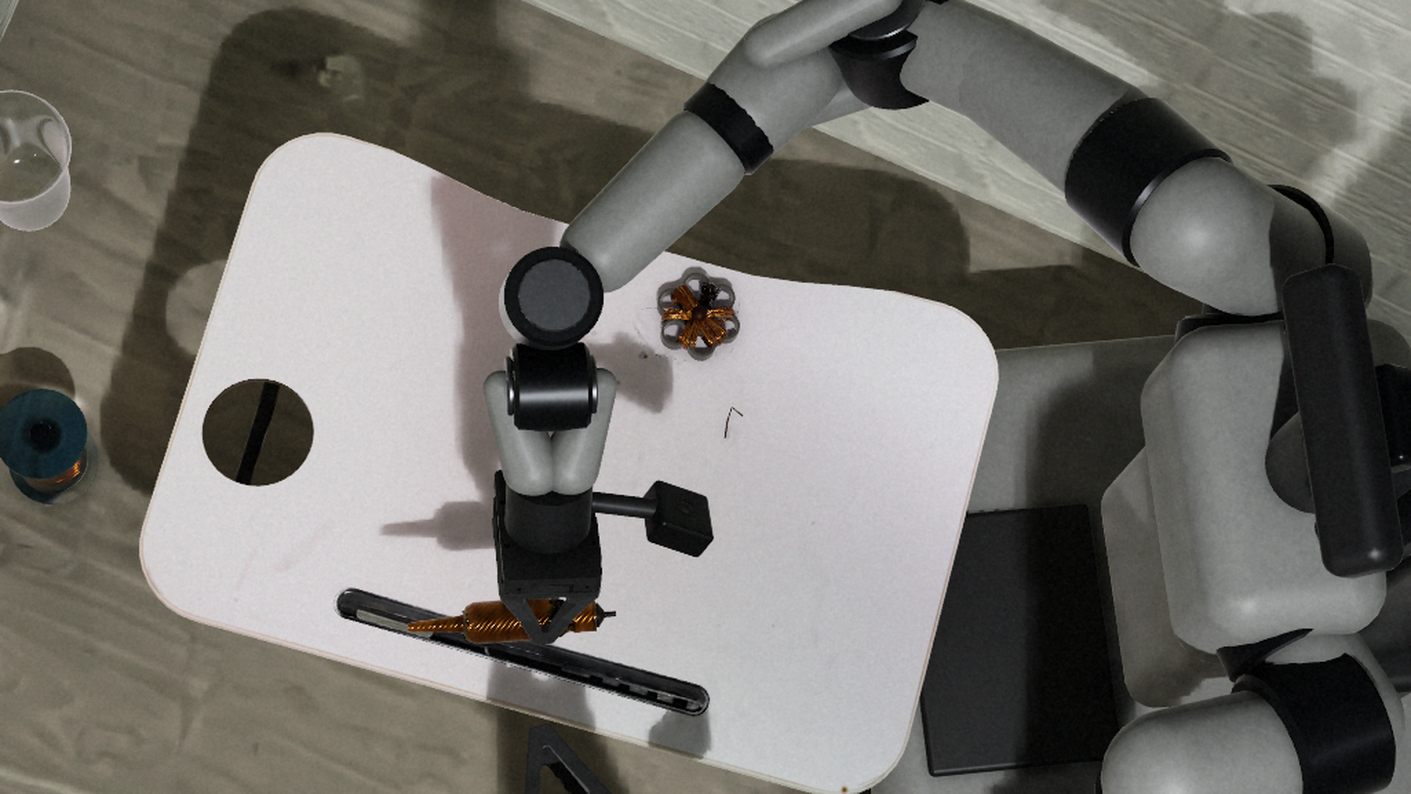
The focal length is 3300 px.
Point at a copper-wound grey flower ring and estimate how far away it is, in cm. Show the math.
Pixel: (697, 310)
Endpoints: (661, 340), (734, 293)
Size in the image = √((734 - 661)² + (340 - 293)²) = 87 px
Physical size ≈ 6.7 cm
Distance from the camera = focal length · physical size / size in the image = 3300 · 6.7 / 87 = 254.1 cm
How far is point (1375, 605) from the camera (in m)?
2.00
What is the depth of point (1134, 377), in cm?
259.2
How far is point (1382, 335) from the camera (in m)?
2.62
